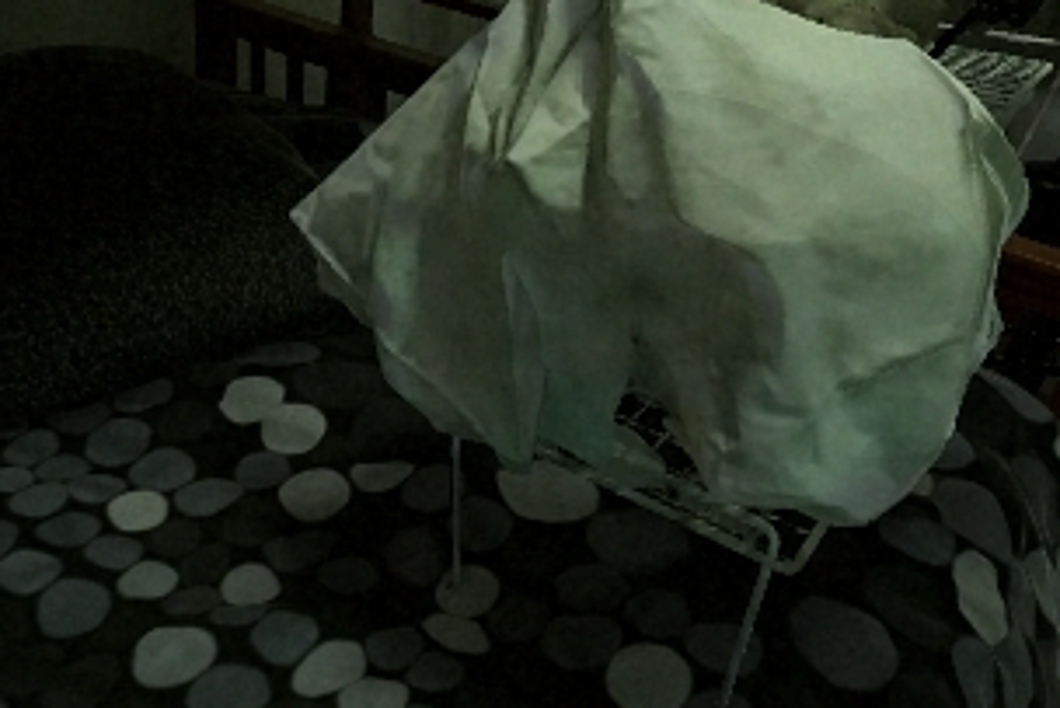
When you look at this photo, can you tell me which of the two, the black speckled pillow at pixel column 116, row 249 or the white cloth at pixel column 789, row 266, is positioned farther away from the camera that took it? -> the black speckled pillow
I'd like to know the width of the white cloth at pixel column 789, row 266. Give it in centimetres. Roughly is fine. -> approx. 33 cm
